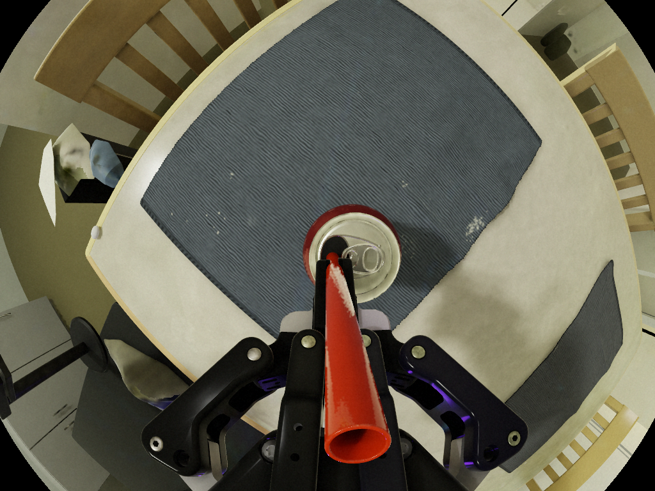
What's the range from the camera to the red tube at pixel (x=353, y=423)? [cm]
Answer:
That's 2.2 cm.
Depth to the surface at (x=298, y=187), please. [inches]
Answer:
I'd estimate 10.1 in.
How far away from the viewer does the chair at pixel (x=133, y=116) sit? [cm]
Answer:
Close to 28.1 cm.
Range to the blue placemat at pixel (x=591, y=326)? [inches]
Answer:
11.2 in from the camera.
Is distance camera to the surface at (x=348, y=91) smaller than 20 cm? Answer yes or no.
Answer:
no
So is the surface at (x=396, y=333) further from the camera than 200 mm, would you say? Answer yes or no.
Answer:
yes
